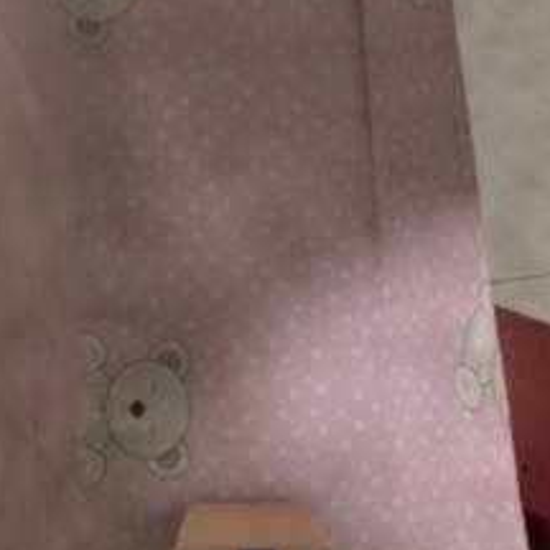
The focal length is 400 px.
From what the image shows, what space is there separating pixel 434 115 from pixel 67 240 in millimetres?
155

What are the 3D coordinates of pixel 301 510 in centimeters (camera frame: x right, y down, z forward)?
(0.8, 8.5, 12.6)

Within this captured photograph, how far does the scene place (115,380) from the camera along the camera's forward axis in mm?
146

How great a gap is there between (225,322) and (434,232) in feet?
0.30

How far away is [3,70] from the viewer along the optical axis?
0.17 metres

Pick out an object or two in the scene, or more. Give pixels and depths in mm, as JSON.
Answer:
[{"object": "square tin", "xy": [199, 520], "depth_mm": 112}]

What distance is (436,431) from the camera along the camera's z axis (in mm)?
159

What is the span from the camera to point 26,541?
0.12 meters

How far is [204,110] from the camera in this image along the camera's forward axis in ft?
0.61

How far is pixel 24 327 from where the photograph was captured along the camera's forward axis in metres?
0.15

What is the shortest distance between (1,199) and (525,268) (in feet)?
2.79

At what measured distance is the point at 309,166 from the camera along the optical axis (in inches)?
7.24

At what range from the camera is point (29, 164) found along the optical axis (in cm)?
16.6

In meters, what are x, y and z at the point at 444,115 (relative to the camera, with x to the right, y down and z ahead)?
(0.063, -0.054, 0.195)

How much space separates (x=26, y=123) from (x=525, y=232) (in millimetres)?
851
